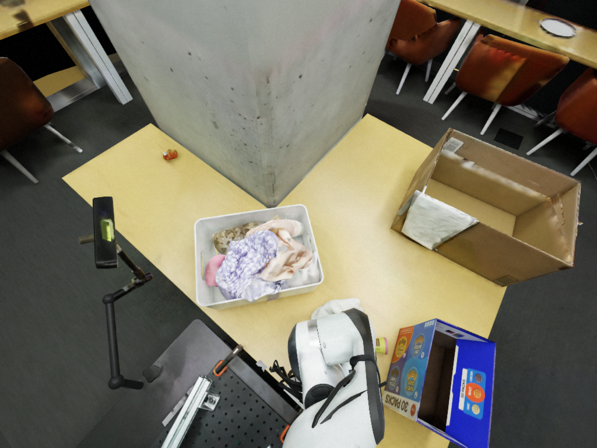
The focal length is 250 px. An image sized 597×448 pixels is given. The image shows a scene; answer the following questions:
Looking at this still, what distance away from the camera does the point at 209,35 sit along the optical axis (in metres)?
0.550

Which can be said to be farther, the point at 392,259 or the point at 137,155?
the point at 137,155

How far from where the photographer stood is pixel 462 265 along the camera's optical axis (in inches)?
38.36

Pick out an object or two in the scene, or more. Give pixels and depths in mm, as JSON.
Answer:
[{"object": "cardboard box", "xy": [506, 213], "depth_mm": 1099}, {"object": "purple checkered cloth", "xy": [263, 245], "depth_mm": 745}, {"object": "peach cloth", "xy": [287, 260], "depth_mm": 714}, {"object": "blue box", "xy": [431, 386], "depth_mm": 794}]

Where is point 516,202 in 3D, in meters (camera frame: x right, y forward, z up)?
(0.907, 1.039, 0.091)

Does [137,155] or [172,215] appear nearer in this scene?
[172,215]

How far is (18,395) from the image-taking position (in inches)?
52.13

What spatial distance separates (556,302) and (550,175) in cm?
134.5

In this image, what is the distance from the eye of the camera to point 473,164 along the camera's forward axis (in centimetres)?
100.8

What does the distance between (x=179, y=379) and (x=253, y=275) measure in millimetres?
410

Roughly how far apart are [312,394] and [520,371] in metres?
1.760

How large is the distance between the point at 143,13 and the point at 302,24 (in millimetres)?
426

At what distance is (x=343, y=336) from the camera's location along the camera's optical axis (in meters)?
0.492

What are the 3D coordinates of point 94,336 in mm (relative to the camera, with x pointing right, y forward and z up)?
(-1193, 1464, -660)

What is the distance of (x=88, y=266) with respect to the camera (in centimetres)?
164.6

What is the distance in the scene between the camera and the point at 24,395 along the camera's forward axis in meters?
1.326

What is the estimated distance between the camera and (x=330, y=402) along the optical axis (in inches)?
13.25

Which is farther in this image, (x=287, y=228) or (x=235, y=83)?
(x=287, y=228)
